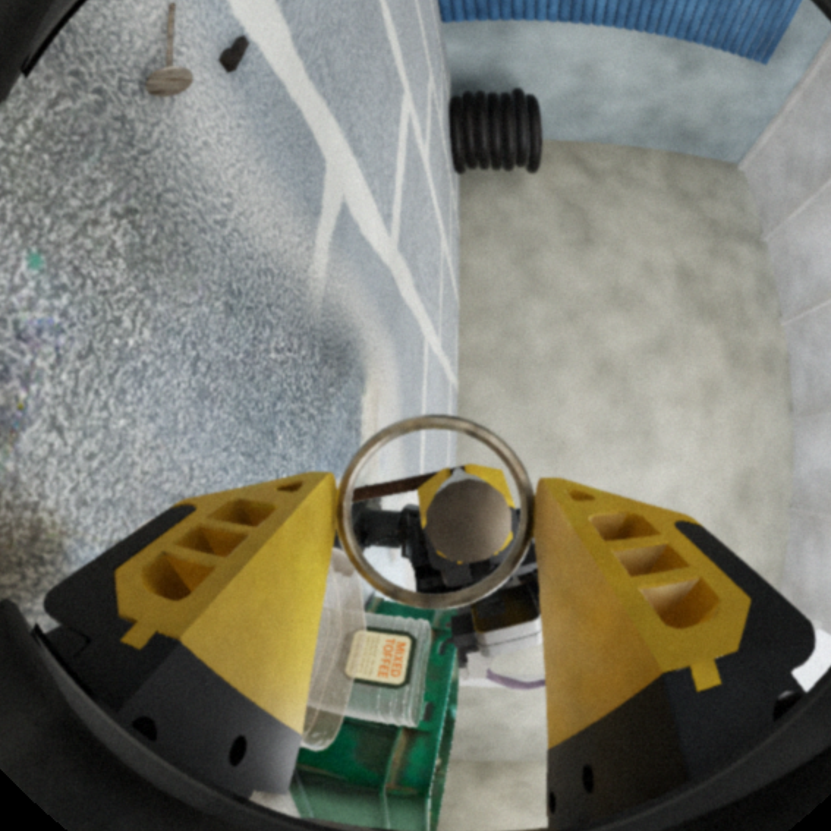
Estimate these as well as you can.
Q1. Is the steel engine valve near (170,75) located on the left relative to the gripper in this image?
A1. yes

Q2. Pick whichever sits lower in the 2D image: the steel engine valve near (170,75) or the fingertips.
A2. the fingertips

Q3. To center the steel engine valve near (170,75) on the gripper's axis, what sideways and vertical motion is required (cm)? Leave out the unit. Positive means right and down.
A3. (-17.9, -15.7)

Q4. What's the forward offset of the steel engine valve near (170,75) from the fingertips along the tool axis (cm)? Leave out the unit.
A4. 16.9

